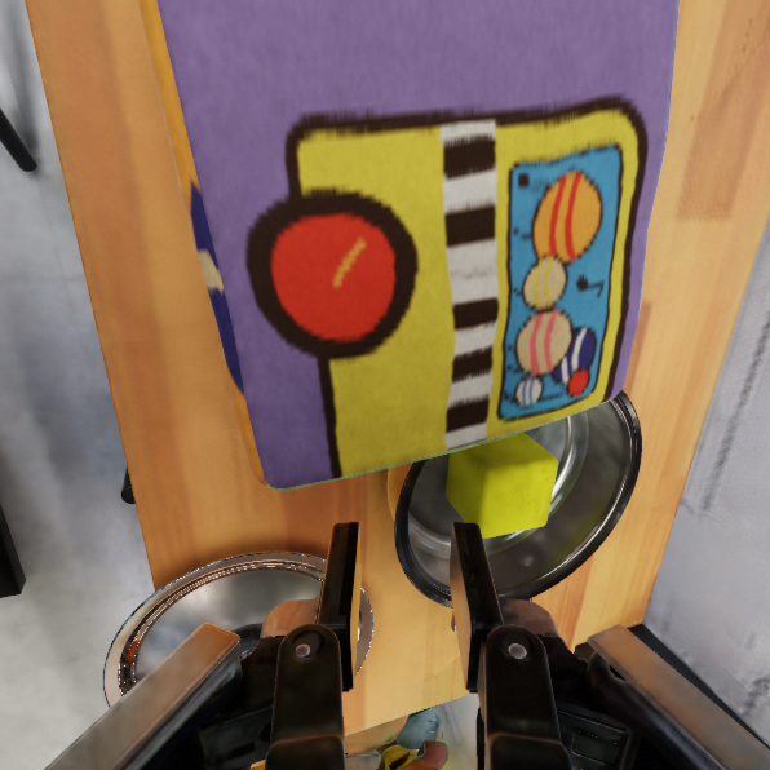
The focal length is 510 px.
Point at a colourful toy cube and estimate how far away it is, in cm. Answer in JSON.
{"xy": [411, 200], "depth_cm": 7.5}
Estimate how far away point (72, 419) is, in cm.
69.1
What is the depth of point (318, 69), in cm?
6.5
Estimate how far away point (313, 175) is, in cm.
7.0
